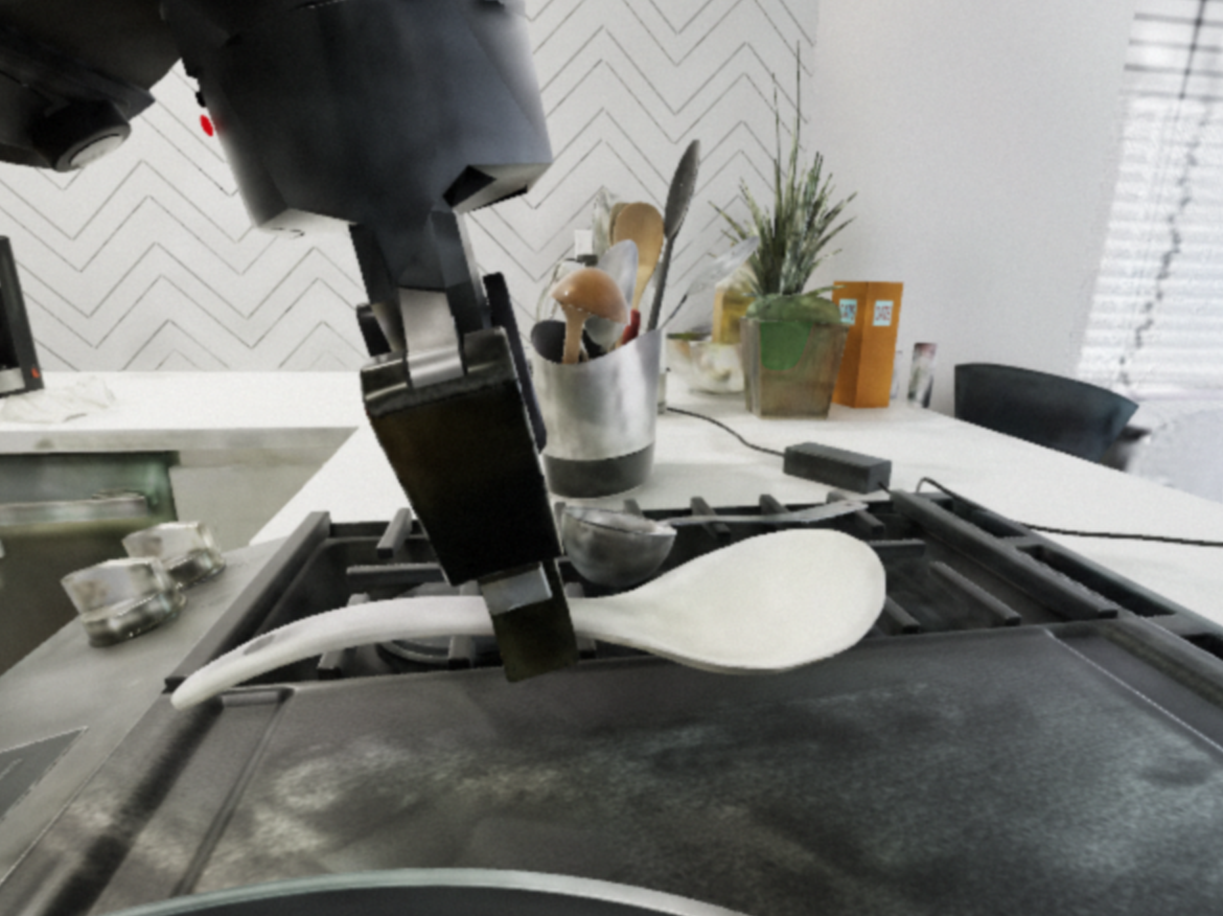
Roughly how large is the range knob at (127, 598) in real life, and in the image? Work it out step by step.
True span: about 5.0 cm
Endpoints: (110, 559), (142, 634)
Span in the image = sqrt((142 - 110)^2 + (634 - 559)^2) = 82 px
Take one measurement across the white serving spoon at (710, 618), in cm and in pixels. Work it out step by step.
True span: about 8.2 cm
Endpoints: (611, 643), (885, 575)
Span in the image = sqrt((885 - 611)^2 + (643 - 575)^2) = 282 px
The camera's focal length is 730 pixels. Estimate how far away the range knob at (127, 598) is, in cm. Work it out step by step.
Distance = focal length * true span / span in the image = 730 * 5.0 / 82 = 44.5 cm
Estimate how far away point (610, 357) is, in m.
0.665
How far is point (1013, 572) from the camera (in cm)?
48.9
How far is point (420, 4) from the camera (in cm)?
13.6
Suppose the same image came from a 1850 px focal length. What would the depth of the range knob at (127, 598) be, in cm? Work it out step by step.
Distance = focal length * true span / span in the image = 1850 * 5.0 / 82 = 112.8 cm
